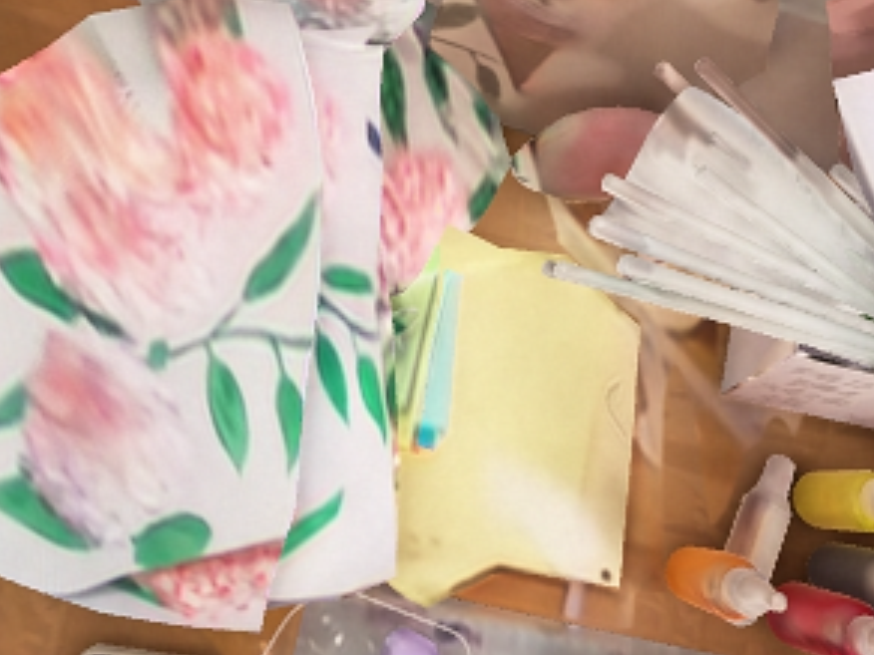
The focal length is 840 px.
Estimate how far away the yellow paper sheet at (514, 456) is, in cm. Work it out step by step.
Physical size ≈ 18.4 cm
Opposite edges: (504, 574), (534, 251)
Size in the image = √((534 − 504)² + (574 − 251)²) = 324 px
Depth = focal length × physical size / size in the image = 840 × 18.4 / 324 = 47.7 cm
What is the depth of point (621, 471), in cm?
48.1
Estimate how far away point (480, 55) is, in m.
0.48
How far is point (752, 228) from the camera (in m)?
0.39
